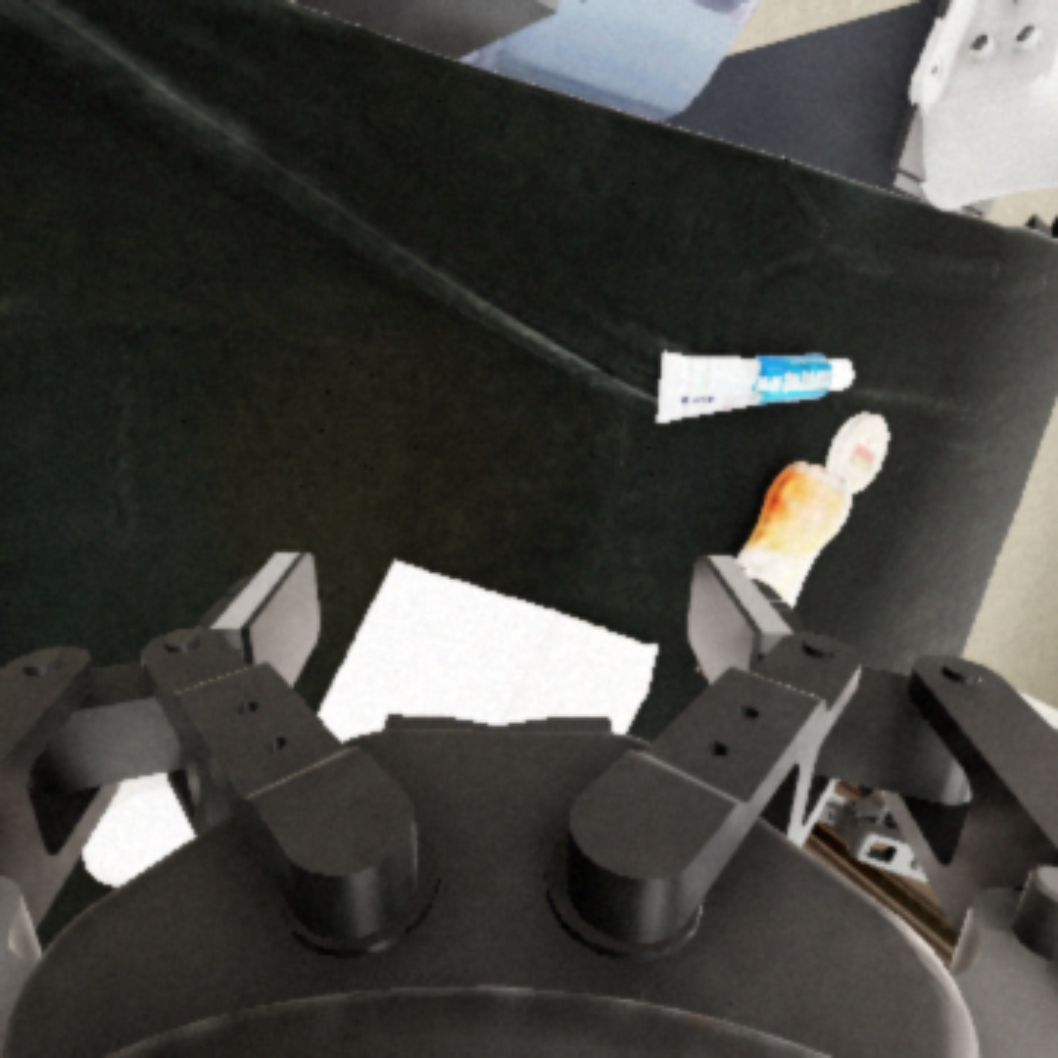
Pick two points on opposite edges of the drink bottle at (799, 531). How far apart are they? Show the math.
Real span ≈ 5.8 cm
Endpoints: (762, 508), (822, 545)
Apparent span = √((822 − 762)² + (545 − 508)²) = 70 px
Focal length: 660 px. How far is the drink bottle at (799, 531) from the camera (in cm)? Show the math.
Depth = focal length × real span / apparent span = 660 × 5.8 / 70 = 54.7 cm
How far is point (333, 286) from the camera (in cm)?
34.9
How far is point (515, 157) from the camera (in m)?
0.377
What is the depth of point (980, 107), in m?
0.508
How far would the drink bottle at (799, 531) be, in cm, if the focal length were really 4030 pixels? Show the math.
Depth = focal length × real span / apparent span = 4030 × 5.8 / 70 = 333.9 cm
